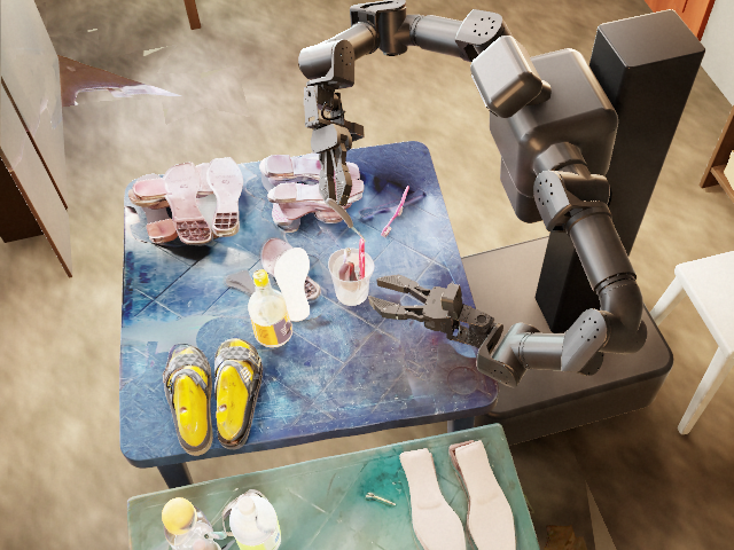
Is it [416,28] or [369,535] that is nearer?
[369,535]

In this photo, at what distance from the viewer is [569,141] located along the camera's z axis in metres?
1.69

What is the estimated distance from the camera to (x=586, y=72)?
1760 millimetres

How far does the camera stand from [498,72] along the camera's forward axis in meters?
1.66

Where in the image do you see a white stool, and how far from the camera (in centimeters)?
(713, 285), 237.8 centimeters

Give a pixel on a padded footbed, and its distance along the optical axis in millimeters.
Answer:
[430,529], 1734 millimeters

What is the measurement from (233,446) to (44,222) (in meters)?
1.37

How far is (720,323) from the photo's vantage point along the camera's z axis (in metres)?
2.30

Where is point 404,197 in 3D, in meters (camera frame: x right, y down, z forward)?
(0.104, -0.215, 2.283)

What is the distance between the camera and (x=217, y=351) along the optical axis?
6.508 feet

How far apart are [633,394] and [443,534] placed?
38.86 inches

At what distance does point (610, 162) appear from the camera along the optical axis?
1882mm

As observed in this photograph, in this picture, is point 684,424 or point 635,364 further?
point 684,424

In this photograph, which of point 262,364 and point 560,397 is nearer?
point 262,364

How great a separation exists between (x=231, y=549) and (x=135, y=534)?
0.697ft

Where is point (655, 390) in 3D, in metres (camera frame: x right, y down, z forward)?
(0.870, 0.347, 2.477)

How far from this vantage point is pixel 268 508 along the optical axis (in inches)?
64.38

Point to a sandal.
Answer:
[189, 417]

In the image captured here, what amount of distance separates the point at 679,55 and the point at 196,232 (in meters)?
1.26

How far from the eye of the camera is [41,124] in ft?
10.29
